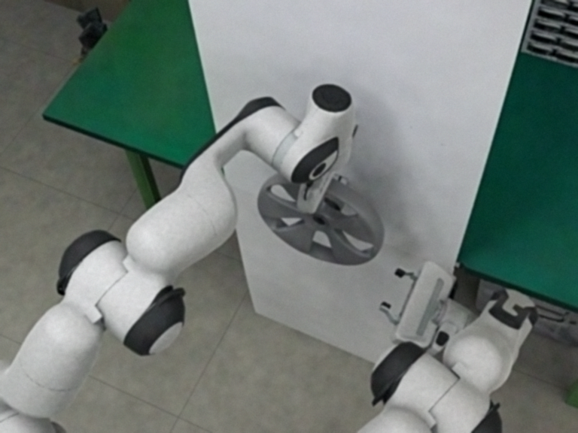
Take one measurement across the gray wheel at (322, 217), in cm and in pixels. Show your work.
Real size ≈ 28.7 cm
Edge pixels: (261, 187), (381, 247)
Size in pixels = √((381 − 261)² + (247 − 187)²) = 134 px
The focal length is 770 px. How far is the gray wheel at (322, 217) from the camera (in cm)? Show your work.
Depth = focal length × real size / size in pixels = 770 × 28.7 / 134 = 164.9 cm
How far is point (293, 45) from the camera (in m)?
1.444
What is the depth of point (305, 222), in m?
1.714
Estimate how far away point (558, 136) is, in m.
1.999
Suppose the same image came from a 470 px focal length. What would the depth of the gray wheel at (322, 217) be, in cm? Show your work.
Depth = focal length × real size / size in pixels = 470 × 28.7 / 134 = 100.7 cm
